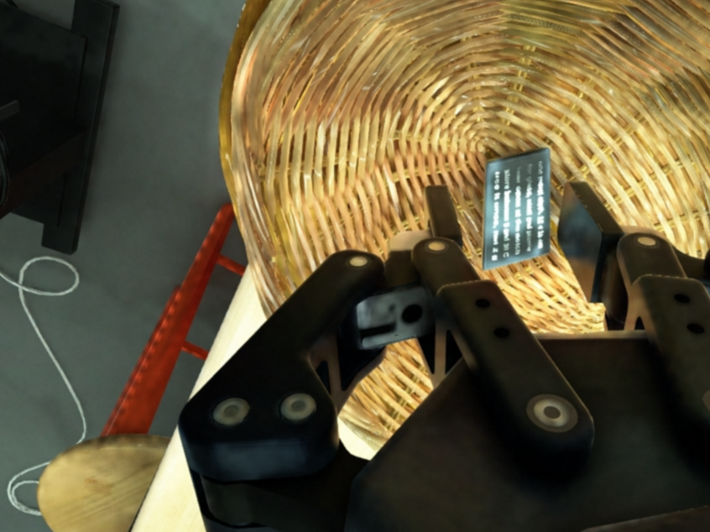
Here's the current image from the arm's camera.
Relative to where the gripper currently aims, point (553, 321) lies 3 cm to the right and 6 cm down.
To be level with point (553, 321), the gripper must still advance 2 cm.
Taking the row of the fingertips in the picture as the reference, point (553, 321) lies below it.
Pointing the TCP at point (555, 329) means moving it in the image down.
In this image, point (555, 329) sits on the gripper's right.
